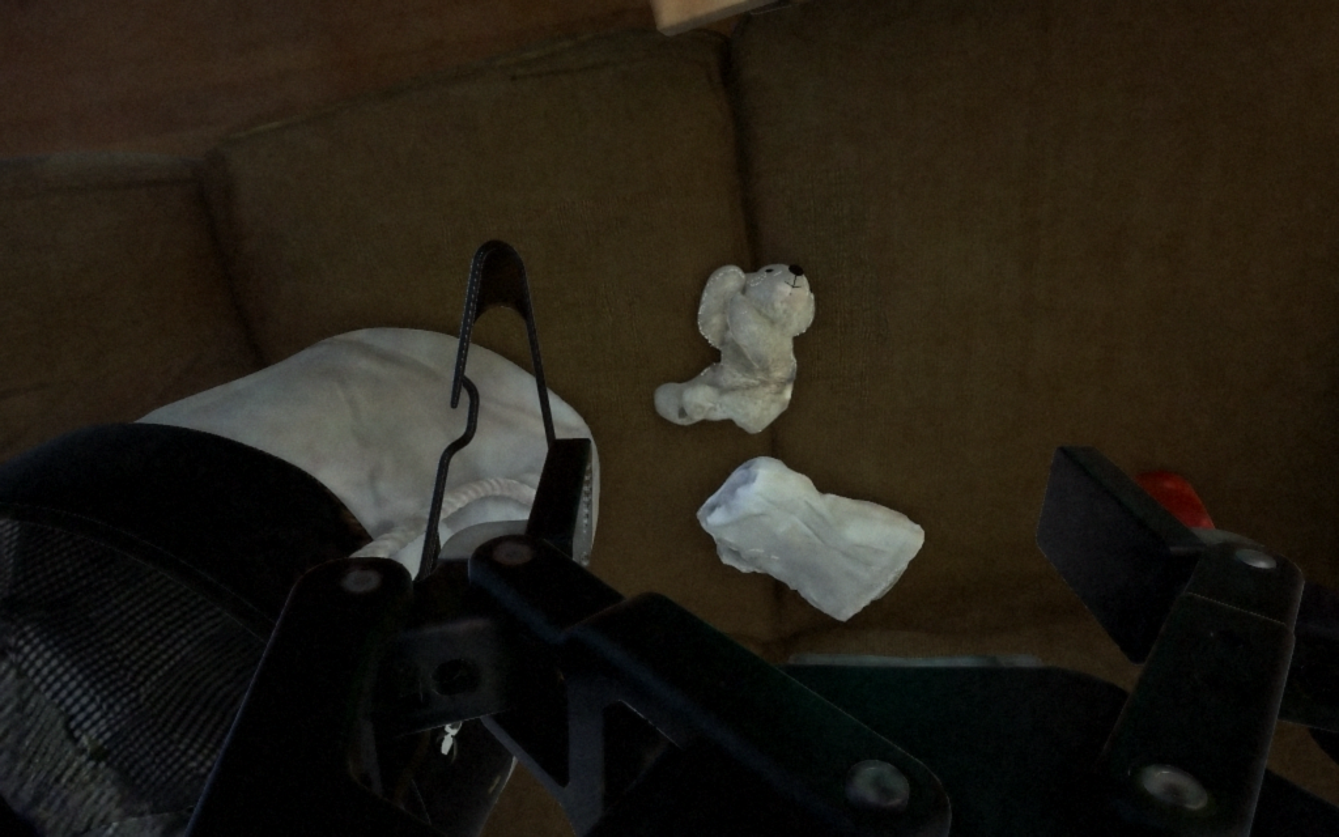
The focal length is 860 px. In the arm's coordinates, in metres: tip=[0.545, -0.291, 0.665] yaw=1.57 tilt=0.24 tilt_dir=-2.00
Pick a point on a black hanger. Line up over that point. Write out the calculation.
Black hanger: at (506, 288)
Where the gripper would land: (835, 223)
Gap right in the image ≈ -0.210 m
Gap up in the image ≈ -0.031 m
Image right, in the arm's axes = (cos(yaw), sin(yaw)) = (cos(1.57), sin(1.57)) = (0.001, 1.000)
Image up, in the arm's axes = (-sin(yaw), cos(yaw)) = (-1.000, 0.001)
Move = gap right × image right + gap up × image up = -0.210 × (0.001, 1.000) + (-0.031) × (-1.000, 0.001) = (0.031, -0.210) m
Goal = tip + move = (0.545, -0.291) + (0.031, -0.210) = (0.576, -0.501) m
Distance to move = √(0.031² + (-0.210)²) = 0.212 m
Lined up to begin with (within 0.02 m)? 0.212 ≥ 0.02, so no
